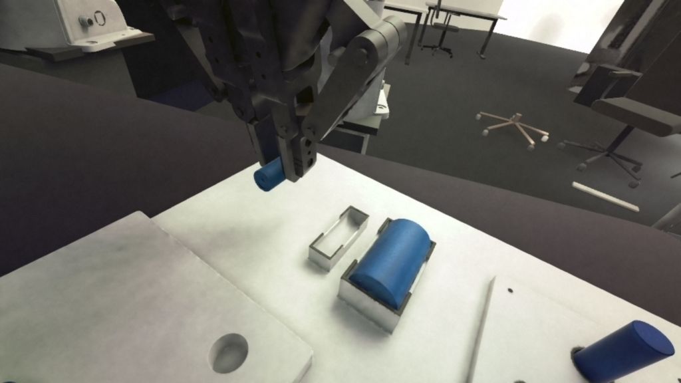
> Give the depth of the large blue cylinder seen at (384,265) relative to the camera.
6.1 in from the camera.
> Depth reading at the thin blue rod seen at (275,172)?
Somewhere near 6.6 in.
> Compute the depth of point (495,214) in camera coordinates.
Looks like 10.6 in.
